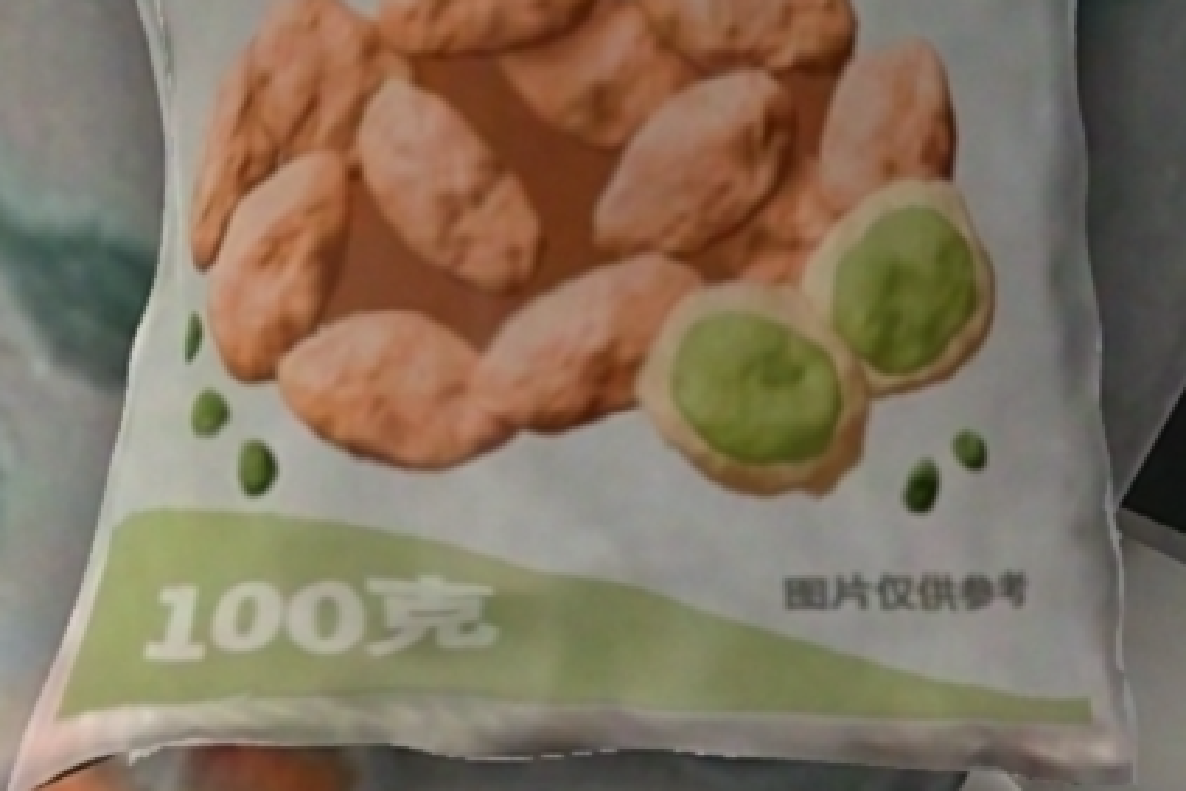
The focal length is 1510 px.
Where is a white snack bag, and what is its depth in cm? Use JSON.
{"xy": [671, 180], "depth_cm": 12.2}
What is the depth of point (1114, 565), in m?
0.15
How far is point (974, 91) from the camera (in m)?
0.14
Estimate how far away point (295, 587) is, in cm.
13.3
